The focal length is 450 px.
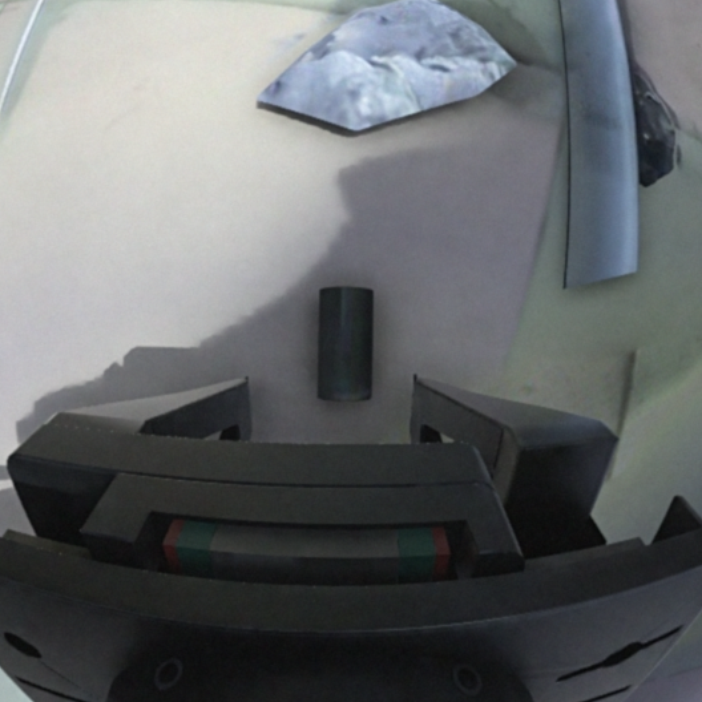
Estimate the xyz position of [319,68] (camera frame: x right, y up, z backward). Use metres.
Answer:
(-0.010, 0.100, -0.139)

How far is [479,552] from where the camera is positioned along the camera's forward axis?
41 millimetres

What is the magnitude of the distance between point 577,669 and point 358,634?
0.106ft

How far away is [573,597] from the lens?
0.04 m

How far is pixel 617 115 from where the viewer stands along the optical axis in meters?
0.16

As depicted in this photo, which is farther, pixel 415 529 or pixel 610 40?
pixel 610 40

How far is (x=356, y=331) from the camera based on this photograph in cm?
14.0

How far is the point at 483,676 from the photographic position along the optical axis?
0.04 m

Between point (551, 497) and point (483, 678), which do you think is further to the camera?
point (551, 497)

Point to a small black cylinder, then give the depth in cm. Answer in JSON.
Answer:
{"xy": [347, 306], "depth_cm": 13.9}

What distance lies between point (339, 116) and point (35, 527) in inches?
5.94

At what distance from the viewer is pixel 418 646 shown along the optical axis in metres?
0.04

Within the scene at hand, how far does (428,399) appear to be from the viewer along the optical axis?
4.41 inches

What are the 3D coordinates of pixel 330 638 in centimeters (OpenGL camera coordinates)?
(-0.2, -2.5, -3.5)

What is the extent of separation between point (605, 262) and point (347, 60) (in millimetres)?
124

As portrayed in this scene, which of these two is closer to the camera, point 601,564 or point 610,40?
point 601,564

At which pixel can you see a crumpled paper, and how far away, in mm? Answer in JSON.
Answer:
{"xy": [368, 53], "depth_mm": 142}

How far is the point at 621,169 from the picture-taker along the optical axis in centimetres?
15.7

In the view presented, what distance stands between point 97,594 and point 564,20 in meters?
0.26
